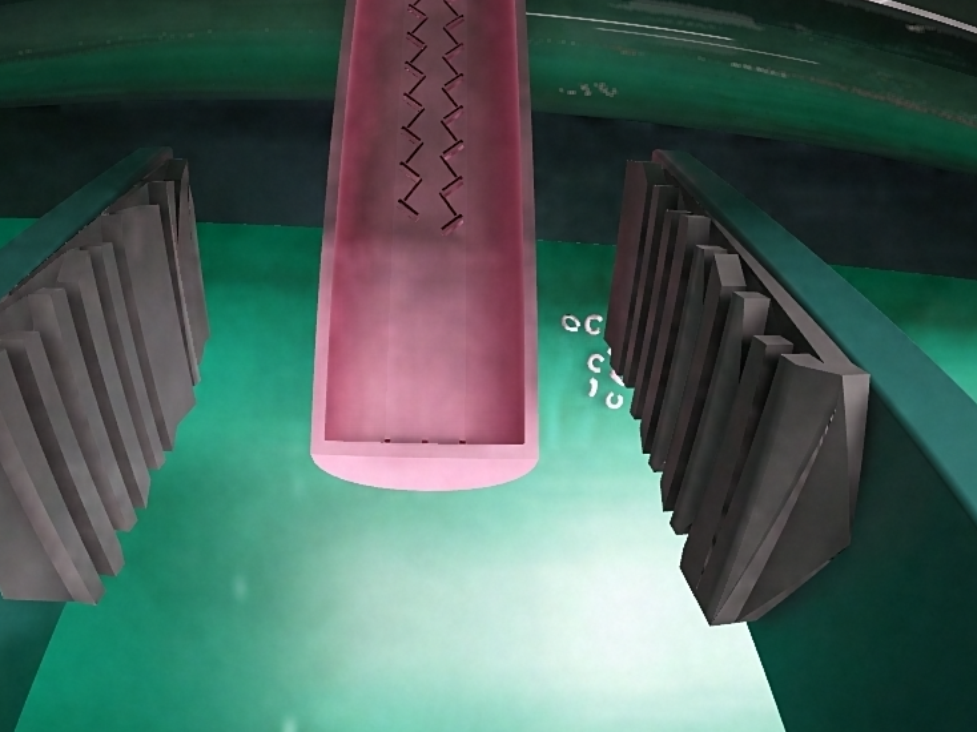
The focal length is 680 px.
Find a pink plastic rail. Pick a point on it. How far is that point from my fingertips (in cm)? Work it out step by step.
Where the fingertips would meet: pixel (409, 247), depth ≈ 7.7 cm
Pink plastic rail: pixel (467, 326), depth ≈ 9.4 cm
Forward = object depth − fingertip depth = 9.4 − 7.7 = 1.7 cm
Right of the fingertips ≈ 0.7 cm
Down from the fingertips ≈ 1.0 cm
Straight-line distance = √(forward² + right² + down²) = √(1.7² + 0.7² + 1.0²) = 2.1 cm
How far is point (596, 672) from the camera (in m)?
0.17
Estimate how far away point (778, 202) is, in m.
0.22
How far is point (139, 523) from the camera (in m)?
0.18
